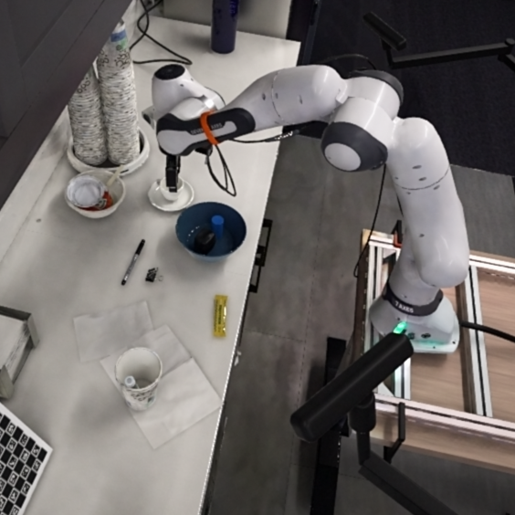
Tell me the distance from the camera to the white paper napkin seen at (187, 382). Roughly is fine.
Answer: About 4 feet.
